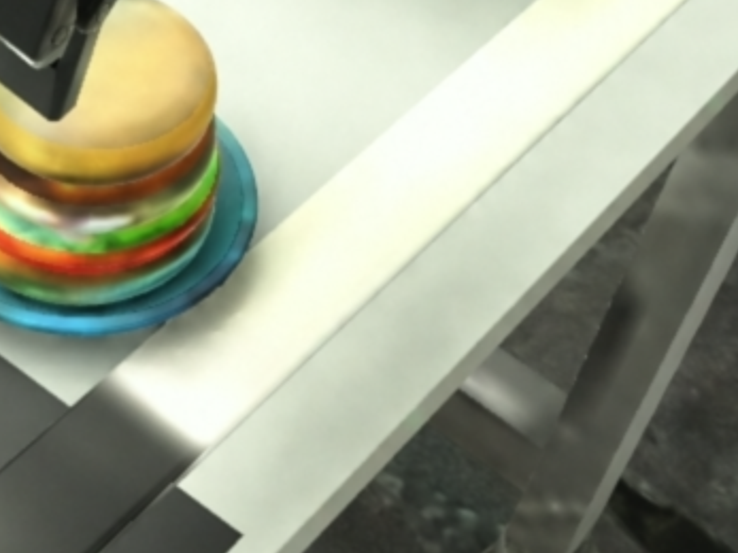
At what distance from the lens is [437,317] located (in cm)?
56.4

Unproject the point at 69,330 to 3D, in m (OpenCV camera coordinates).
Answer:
(-0.080, 0.014, 0.520)

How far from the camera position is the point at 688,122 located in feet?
2.076

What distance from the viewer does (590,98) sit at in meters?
0.631

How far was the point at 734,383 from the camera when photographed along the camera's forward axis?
159.1 centimetres

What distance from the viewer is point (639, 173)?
615 millimetres

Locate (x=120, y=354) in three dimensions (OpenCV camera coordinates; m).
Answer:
(-0.068, 0.021, 0.537)

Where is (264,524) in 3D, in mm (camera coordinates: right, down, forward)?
(-27, 65, 511)

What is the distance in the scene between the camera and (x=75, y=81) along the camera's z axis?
0.437 meters

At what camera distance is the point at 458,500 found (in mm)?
1474

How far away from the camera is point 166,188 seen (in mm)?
515

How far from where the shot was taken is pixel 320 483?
20.55 inches
